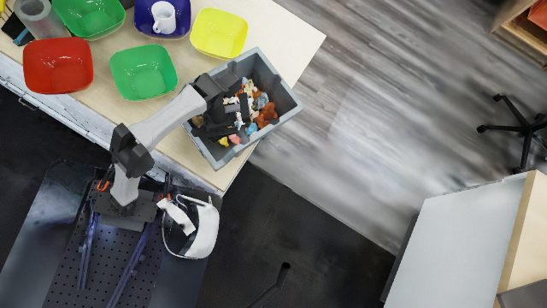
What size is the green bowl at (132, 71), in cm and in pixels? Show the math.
Actual span ≈ 20.0 cm
Opposite edges: (114, 82), (172, 63)
Span in pixels = √((172 − 114)² + (82 − 63)²) = 61 px
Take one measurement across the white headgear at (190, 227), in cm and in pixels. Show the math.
Actual span ≈ 21.4 cm
Opposite edges: (185, 195), (196, 259)
Span in pixels = √((196 − 185)² + (259 − 195)²) = 65 px
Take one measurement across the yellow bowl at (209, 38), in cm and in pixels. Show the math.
Actual span ≈ 19.8 cm
Opposite edges: (193, 25), (245, 42)
Span in pixels = √((245 − 193)² + (42 − 25)²) = 55 px
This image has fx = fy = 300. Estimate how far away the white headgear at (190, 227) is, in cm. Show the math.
Depth = focal length × actual span ÷ span in pixels = 300 × 21.4 ÷ 65 = 98.8 cm
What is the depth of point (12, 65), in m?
1.214
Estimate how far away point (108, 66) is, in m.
1.092
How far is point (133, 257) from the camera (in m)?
1.007
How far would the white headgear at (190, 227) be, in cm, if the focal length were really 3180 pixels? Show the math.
Depth = focal length × actual span ÷ span in pixels = 3180 × 21.4 ÷ 65 = 1047.0 cm
